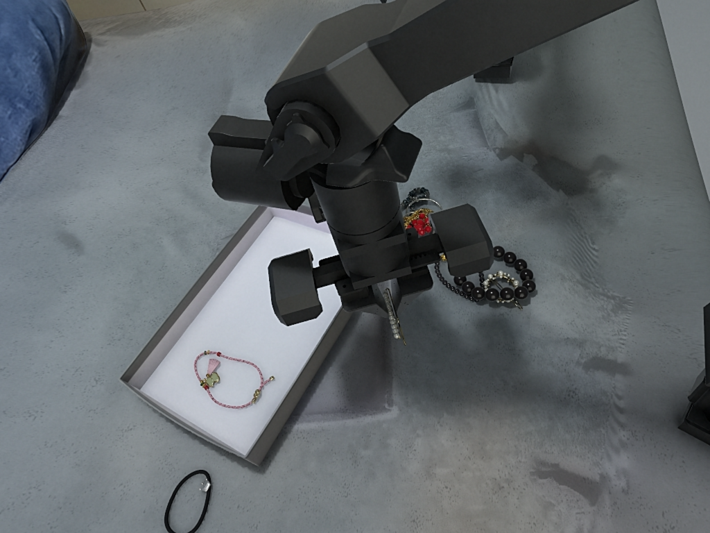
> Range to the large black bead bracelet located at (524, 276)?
55.1 cm from the camera.
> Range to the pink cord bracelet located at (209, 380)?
56.4 cm from the camera.
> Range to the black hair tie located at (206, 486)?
49.4 cm from the camera.
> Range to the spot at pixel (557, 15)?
18.6 cm from the camera.
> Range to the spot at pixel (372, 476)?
47.1 cm from the camera.
